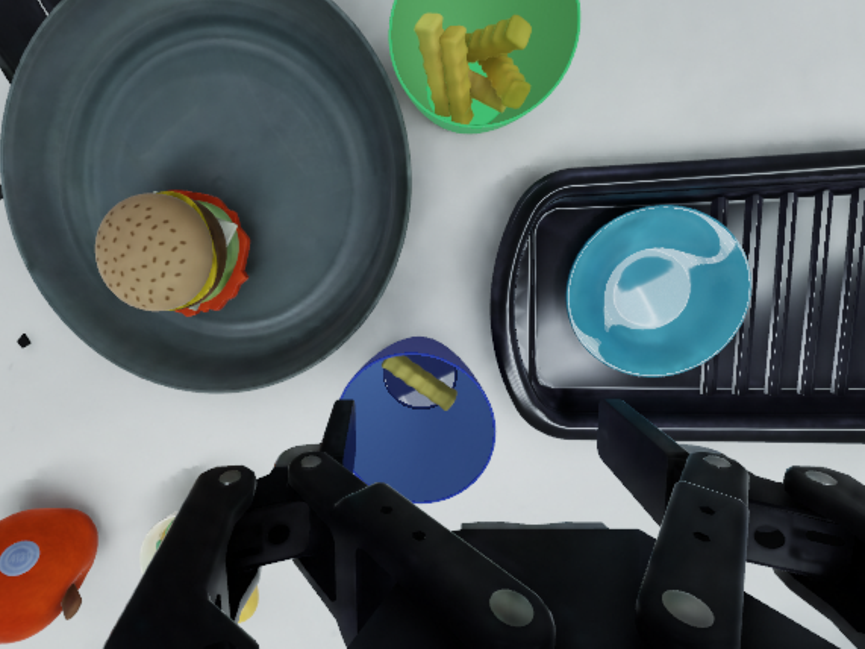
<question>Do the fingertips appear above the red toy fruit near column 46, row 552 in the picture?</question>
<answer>yes</answer>
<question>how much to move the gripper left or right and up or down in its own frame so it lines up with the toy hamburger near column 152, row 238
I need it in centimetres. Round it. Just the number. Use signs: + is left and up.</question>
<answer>[+15, +6]</answer>
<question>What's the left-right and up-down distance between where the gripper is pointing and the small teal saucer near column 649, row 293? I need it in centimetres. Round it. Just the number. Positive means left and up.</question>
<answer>[-12, +3]</answer>
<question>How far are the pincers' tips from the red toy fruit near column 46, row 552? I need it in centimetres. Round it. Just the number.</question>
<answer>31</answer>
